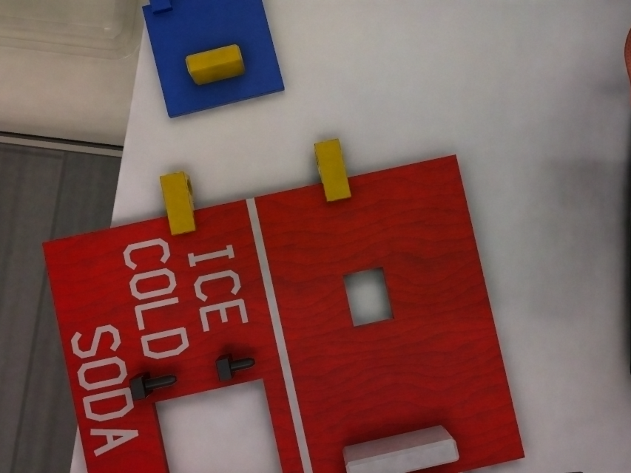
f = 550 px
<question>How far off is the hatch at [197, 42] from whoever took this picture? I need it in centimeters.</question>
<answer>28</answer>
<question>What distance is the door at [270, 255] from the camera at? I need it in centimeters.</question>
<answer>27</answer>
<question>Find the depth of point [553, 35]. I need it in centimeters.</question>
<answer>29</answer>
<question>From the camera, how far is point [521, 134]? I need it in centimeters.</question>
<answer>28</answer>
<question>Work out how far point [463, 55] is from the camera's viewpoint. I need it in centimeters.</question>
<answer>28</answer>
